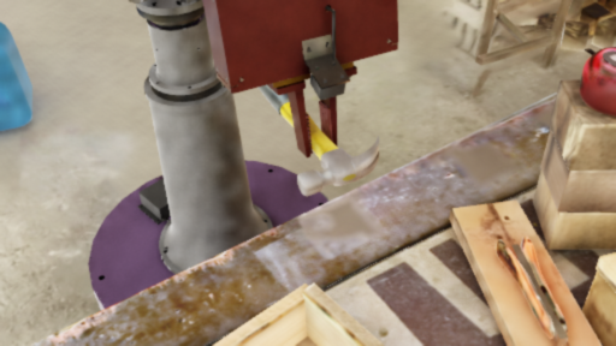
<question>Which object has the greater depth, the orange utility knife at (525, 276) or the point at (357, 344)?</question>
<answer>The orange utility knife at (525, 276).</answer>
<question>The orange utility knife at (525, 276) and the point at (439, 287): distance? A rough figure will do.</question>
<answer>Roughly 10 cm.</answer>
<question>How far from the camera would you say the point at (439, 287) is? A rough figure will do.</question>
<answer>Roughly 74 cm.</answer>
